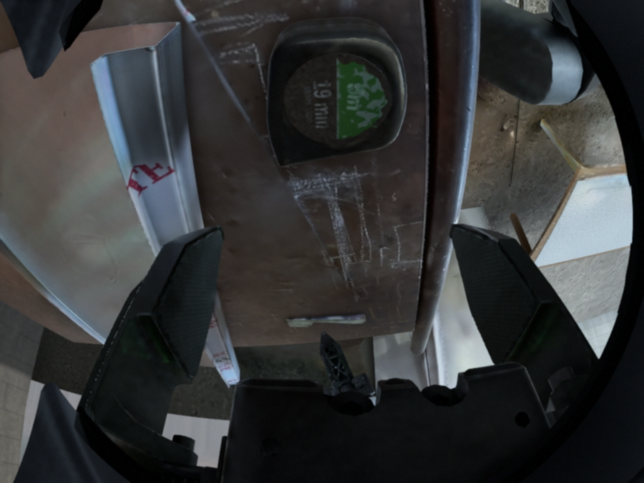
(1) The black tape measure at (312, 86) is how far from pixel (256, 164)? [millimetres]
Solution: 100 mm
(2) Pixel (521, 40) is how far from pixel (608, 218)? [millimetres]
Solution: 1320 mm
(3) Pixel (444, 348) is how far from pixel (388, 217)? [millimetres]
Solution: 1005 mm
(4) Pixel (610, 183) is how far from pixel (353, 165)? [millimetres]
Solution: 1214 mm
